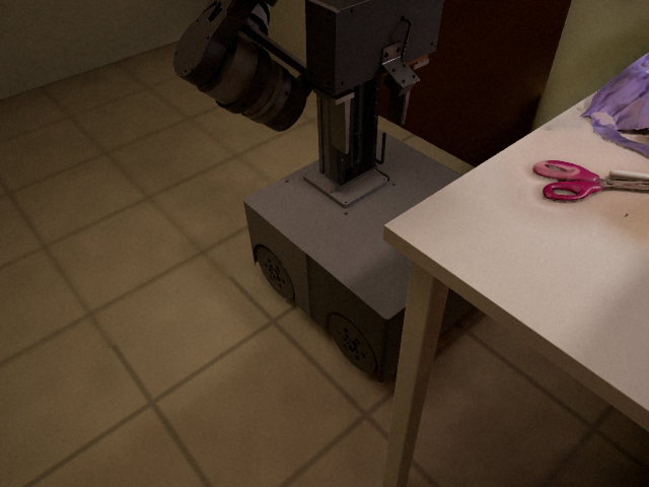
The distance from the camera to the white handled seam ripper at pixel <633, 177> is 0.68 meters.
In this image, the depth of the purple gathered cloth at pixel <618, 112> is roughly 0.78 meters.
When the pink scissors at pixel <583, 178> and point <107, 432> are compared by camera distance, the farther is point <107, 432>.
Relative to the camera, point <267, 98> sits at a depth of 0.56 meters.
